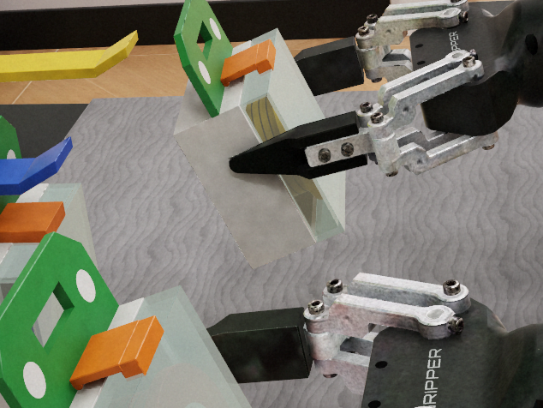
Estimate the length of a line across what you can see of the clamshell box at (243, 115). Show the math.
Real span ≈ 12.2 cm
Edges: (184, 4), (312, 245)
Apparent span = √((312 − 184)² + (245 − 4)²) = 273 px
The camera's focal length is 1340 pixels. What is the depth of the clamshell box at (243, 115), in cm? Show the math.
Distance from the camera = focal length × real span ÷ apparent span = 1340 × 12.2 ÷ 273 = 59.9 cm
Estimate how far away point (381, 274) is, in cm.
77.1
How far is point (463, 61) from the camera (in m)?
0.556
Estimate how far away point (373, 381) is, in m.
0.397
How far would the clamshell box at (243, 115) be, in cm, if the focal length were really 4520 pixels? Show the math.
Distance from the camera = focal length × real span ÷ apparent span = 4520 × 12.2 ÷ 273 = 202.0 cm
